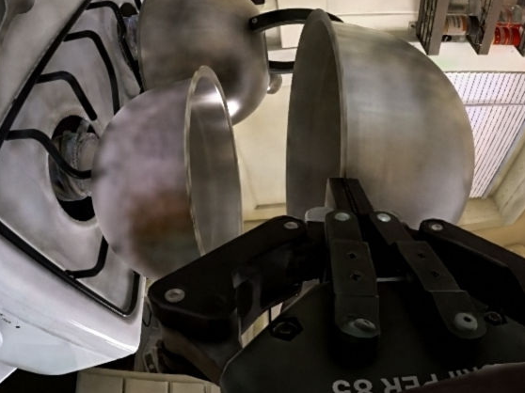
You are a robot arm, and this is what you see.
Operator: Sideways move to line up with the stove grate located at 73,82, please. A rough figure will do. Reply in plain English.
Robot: Lining my fingers up with the stove grate located at 73,82 takes a sideways move of 18 centimeters left.
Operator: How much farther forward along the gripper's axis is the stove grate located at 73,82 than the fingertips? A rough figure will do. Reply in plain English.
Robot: The forward distance from the fingertips along the approach axis to the stove grate located at 73,82 is 8 centimeters.
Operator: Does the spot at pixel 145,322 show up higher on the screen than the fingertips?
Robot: No.
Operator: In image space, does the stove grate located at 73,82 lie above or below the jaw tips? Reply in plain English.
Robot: The stove grate located at 73,82 appears above the jaw tips in the frame.
